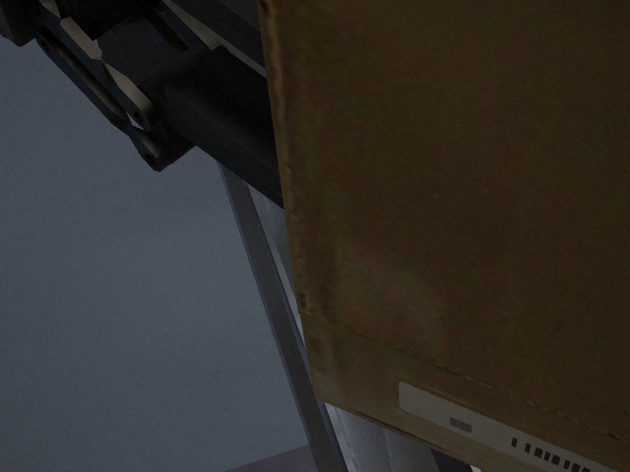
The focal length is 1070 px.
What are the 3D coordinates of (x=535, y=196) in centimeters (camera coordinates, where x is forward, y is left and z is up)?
(19.4, -4.0, 0.7)

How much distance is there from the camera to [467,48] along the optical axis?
173 mm

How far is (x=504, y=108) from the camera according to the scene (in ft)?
0.591

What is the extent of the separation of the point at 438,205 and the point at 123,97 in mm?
129

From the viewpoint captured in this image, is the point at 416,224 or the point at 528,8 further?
the point at 416,224

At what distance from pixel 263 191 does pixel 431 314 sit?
0.219 feet

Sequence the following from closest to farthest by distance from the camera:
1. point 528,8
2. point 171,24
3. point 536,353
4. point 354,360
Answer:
point 528,8 → point 536,353 → point 354,360 → point 171,24

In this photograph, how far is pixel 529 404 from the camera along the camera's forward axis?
25.4 centimetres

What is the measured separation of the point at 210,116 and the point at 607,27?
0.149 metres

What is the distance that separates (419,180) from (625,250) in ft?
0.132

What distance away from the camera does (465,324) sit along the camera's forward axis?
24.0 centimetres

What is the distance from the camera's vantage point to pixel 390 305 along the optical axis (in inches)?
9.80

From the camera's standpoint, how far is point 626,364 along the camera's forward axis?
22.2 centimetres

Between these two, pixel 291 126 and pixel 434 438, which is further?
pixel 434 438

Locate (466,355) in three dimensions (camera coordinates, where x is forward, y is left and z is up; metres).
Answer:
(0.250, -0.035, -0.028)

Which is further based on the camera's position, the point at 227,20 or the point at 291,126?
the point at 227,20

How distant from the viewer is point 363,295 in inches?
9.89

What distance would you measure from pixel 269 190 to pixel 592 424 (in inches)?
3.97

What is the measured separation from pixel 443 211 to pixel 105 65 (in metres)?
0.135

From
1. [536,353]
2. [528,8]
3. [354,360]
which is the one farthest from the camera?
[354,360]

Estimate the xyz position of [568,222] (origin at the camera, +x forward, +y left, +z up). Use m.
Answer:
(0.195, -0.046, 0.002)

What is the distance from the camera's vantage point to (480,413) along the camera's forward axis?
271mm

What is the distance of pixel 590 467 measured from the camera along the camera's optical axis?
0.266 metres
